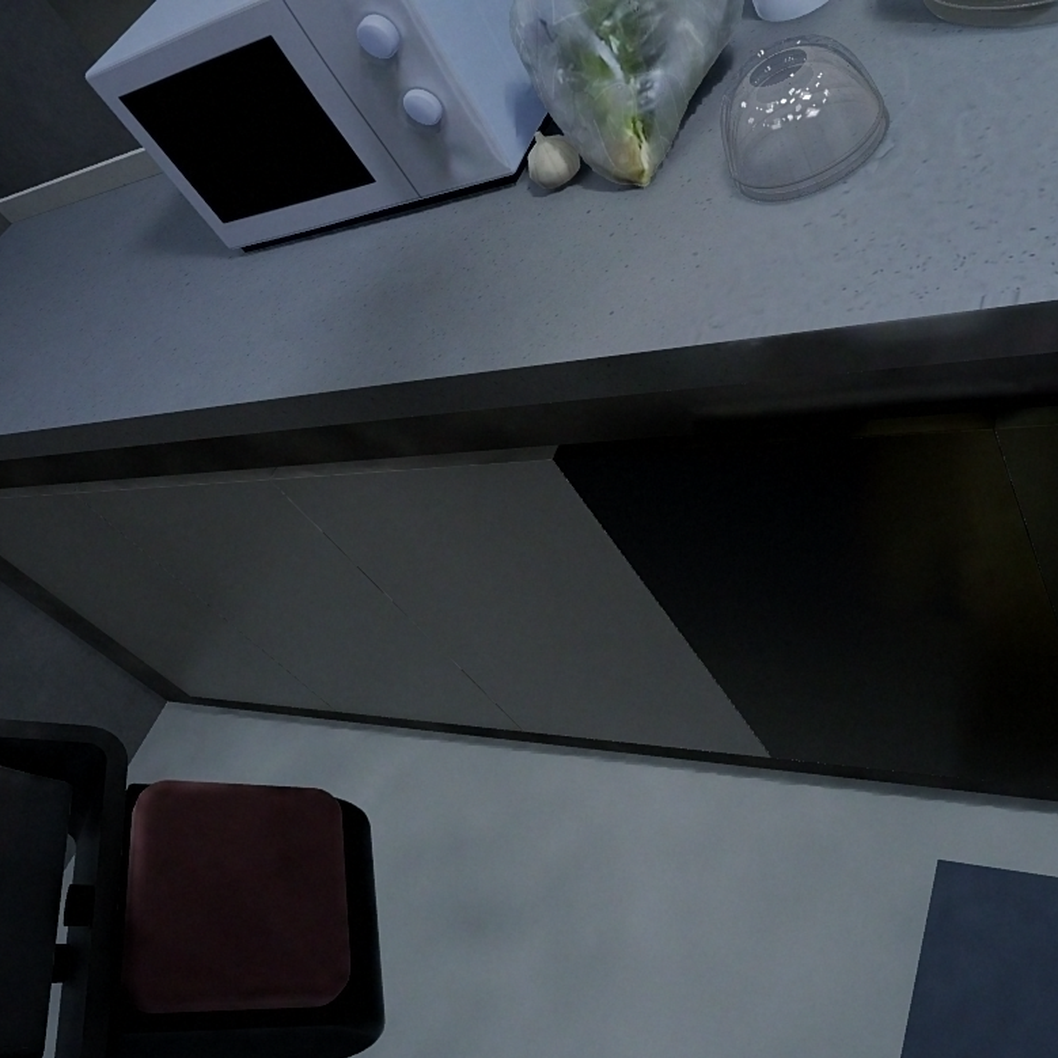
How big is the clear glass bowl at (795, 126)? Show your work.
Physical span ≈ 11.9 cm
Edge pixels: (724, 149), (865, 69)
Apparent span = sqrt((865 - 724)^2 + (149 - 69)^2) = 162 px
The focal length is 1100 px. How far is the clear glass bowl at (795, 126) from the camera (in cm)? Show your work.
Distance = focal length * physical span / apparent span = 1100 * 11.9 / 162 = 80.8 cm
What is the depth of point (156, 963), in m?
0.098
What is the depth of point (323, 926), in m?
0.107
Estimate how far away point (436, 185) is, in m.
1.144
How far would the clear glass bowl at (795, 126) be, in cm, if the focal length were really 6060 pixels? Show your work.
Distance = focal length * physical span / apparent span = 6060 * 11.9 / 162 = 445.1 cm
